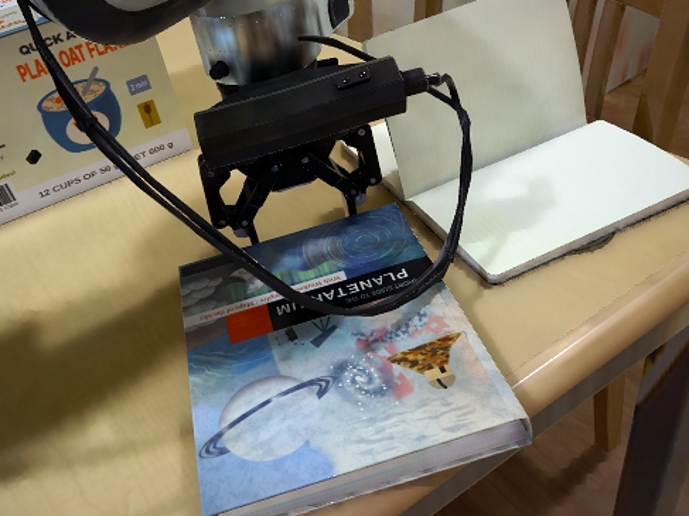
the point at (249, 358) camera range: 451 millimetres
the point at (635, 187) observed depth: 557 millimetres
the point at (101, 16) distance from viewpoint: 353 millimetres
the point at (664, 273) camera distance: 495 millimetres
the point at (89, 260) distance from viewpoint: 629 millimetres
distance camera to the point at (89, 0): 345 millimetres
